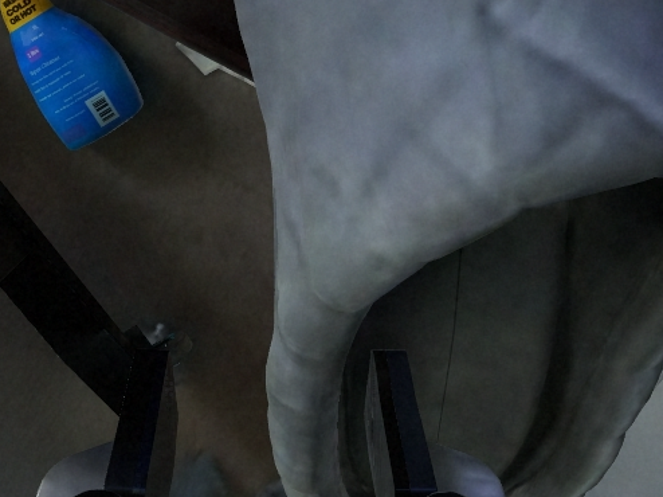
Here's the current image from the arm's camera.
Question: Camera-to-blue spray bottle at column 89, row 71 range in centimeters? No need to be exact. Don't use digits.
Answer: eighty-five centimetres

Question: Not the pixel distance, the real one: how far is the spot at column 430, row 258 from the blue spray bottle at column 89, row 71 in centimeters? No need to be exact. Don't use digits.
Answer: eighty-one centimetres

Question: How much distance separates the camera from the spot at column 541, row 366 in centimeters? No need to be exact. Don't use digits.
Answer: nineteen centimetres

Question: Order the spot at column 106, row 77 and the spot at column 502, row 403 by distance to the camera: which is closest?
Answer: the spot at column 502, row 403

Question: If I'm looking through this camera, how far away is the spot at column 81, row 102 in centimeters? No need to be exact. Don't use digits.
Answer: eighty-six centimetres

Question: Depth reading at the spot at column 430, row 258 in centimeters? No need to be exact. Don't use digits.
Answer: twelve centimetres

Question: Of the spot at column 510, row 406 and the spot at column 82, row 118, which sits deeper in the scene?
Answer: the spot at column 82, row 118

